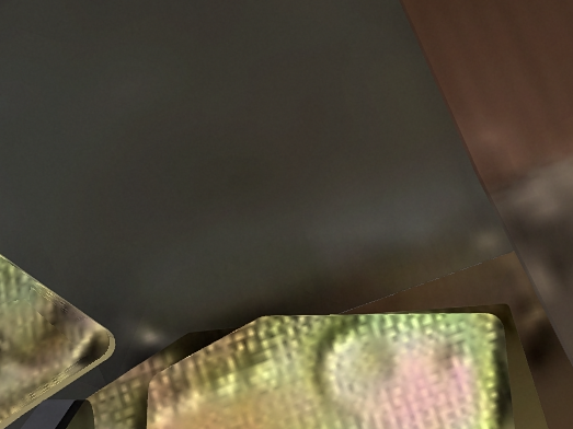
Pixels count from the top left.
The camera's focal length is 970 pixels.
Query: Of the two, pixel (272, 333) and pixel (138, 92), which is closest to the camera?
Result: pixel (272, 333)
Query: Checking: how far is pixel (199, 347) from my camera right now? (Unit: inches)
Result: 6.5
Query: Distance of pixel (305, 31) from the lens? (Unit: inches)
Result: 7.2
Query: What's the camera depth reading for pixel (55, 71)? (Unit: inches)
Result: 7.3
Query: I'd like the distance from the camera to pixel (173, 264). (Unit: inches)
Result: 6.9
Query: Could you work out the distance between pixel (199, 347) and pixel (78, 143)? (Unit: inches)
Result: 1.8
